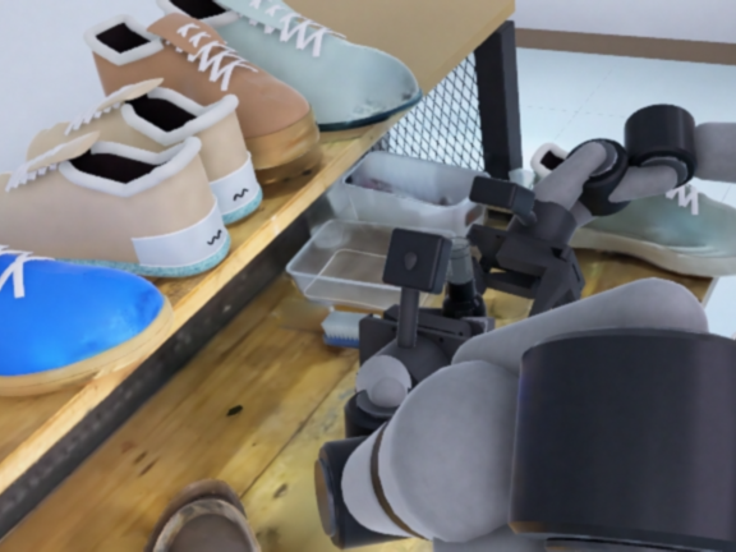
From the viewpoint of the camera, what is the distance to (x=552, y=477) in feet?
0.942

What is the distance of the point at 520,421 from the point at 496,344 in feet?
0.181

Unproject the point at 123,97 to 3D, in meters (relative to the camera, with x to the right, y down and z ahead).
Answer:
(-0.196, -0.143, 0.766)

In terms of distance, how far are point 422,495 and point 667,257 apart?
2.609ft

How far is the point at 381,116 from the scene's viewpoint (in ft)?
2.817

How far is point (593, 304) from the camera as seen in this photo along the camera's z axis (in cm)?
33.1

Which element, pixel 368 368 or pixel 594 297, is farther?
pixel 368 368

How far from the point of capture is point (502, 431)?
33.5cm

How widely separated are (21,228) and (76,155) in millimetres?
93

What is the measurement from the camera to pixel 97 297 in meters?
0.624

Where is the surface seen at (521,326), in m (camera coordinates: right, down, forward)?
(0.058, 0.019, 0.358)

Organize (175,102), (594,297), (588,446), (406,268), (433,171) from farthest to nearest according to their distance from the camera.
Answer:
1. (433,171)
2. (175,102)
3. (406,268)
4. (594,297)
5. (588,446)

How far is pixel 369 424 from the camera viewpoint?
600 millimetres

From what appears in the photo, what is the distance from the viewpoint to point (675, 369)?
27.9 cm

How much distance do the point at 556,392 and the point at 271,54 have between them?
2.125 ft

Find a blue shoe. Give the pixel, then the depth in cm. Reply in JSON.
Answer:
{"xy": [7, 306], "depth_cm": 61.7}

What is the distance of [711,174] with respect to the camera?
0.864 meters

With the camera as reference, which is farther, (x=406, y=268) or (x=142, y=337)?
(x=406, y=268)
